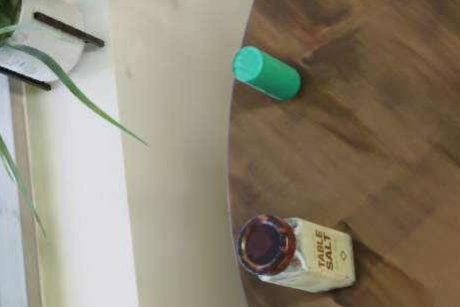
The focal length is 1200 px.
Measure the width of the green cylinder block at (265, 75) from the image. 28 mm.
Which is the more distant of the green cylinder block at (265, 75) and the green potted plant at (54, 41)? The green potted plant.
